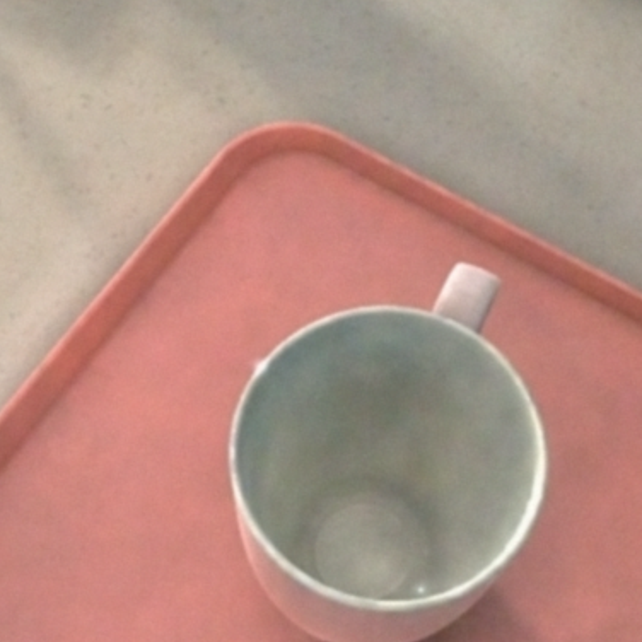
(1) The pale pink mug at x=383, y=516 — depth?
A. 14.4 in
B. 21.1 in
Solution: A
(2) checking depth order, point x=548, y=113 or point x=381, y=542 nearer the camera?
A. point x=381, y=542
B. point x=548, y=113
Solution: A
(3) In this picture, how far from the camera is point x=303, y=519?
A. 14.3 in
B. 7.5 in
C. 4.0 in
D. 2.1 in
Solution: A
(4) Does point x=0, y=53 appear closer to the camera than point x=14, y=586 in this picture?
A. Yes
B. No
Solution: B
